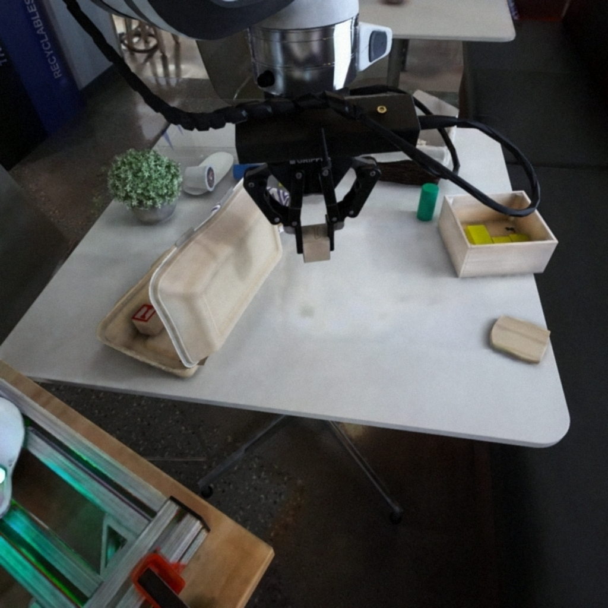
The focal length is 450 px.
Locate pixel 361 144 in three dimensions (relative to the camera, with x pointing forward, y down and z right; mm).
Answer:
(323, -115, 41)

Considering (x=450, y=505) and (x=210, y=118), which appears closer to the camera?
(x=210, y=118)

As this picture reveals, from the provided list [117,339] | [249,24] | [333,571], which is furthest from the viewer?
[333,571]

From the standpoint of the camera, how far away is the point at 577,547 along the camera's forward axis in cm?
66.4

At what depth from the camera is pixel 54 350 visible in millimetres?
627

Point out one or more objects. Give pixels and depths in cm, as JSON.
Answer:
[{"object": "green potted plant", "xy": [138, 179], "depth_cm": 73.8}, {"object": "beige takeaway container", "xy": [215, 257], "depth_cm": 49.1}, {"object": "light tan wooden block", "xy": [507, 331], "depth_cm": 61.1}, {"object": "green cylinder", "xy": [428, 190], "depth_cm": 75.2}]

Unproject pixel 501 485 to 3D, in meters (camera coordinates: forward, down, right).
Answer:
(0.759, 0.308, 0.335)

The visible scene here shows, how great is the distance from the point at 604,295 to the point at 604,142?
2.436ft

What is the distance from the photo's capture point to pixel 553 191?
1.272 meters

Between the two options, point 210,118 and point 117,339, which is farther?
point 117,339

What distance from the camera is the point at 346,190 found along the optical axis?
2.846ft

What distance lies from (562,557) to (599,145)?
1.309 meters

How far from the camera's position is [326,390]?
56.9 cm

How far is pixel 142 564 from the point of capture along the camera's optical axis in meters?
0.365

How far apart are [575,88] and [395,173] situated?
135.8 centimetres

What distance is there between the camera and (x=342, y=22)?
32.4cm

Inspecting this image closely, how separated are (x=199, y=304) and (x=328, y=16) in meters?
0.285

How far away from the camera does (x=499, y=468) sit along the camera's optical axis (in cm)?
78.4
